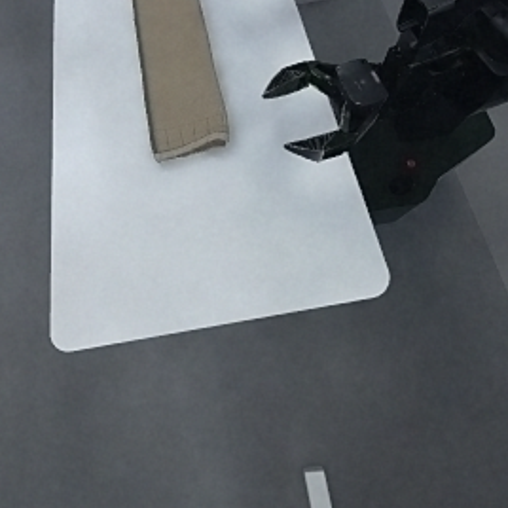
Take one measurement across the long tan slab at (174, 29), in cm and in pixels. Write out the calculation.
Physical size ≈ 16.6 cm
Opposite edges: (136, 38), (204, 23)
Size in pixels = sqrt((204 - 136)^2 + (38 - 23)^2) = 70 px
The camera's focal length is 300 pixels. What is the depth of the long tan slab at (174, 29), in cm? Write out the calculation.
Distance from the camera = focal length * physical size / size in pixels = 300 * 16.6 / 70 = 71.1 cm
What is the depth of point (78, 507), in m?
1.148
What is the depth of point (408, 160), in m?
1.032
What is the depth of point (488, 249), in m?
1.213
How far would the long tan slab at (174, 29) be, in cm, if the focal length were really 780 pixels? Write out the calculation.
Distance from the camera = focal length * physical size / size in pixels = 780 * 16.6 / 70 = 185.0 cm
